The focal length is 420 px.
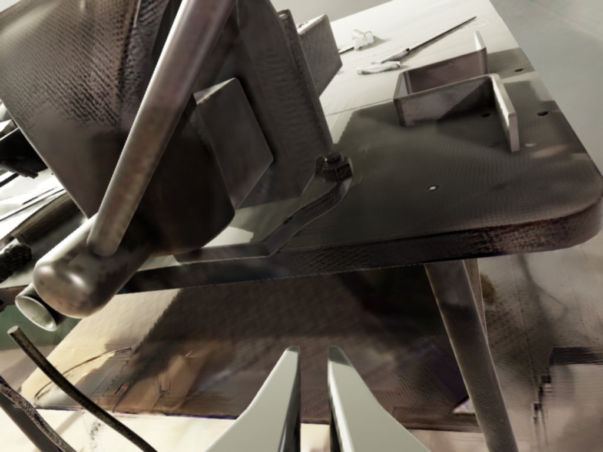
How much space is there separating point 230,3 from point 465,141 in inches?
9.04

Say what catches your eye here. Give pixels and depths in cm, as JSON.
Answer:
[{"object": "bent metal strip", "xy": [416, 96], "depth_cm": 33.2}, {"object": "thin curved tube", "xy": [15, 397], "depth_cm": 40.7}]

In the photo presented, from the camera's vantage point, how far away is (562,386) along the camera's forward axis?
1.000 meters

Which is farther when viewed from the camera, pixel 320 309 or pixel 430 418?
pixel 320 309

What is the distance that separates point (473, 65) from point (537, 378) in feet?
3.077

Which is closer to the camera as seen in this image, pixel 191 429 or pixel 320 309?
pixel 320 309

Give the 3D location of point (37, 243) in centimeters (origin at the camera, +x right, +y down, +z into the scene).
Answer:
(-26.2, 1.7, 41.8)

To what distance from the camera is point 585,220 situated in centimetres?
19.3

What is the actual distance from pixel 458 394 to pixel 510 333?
2.559 feet

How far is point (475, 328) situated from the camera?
385 millimetres

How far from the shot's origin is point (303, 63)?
0.959 ft

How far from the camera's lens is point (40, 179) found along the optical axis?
2.356 feet

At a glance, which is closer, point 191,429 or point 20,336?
point 20,336

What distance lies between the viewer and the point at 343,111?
45.2cm

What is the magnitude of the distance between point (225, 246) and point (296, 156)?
73mm

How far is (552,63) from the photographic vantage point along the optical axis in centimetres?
137.2

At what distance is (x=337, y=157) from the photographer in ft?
0.896

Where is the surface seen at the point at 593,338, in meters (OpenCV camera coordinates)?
(0.745, 0.288, 1.077)
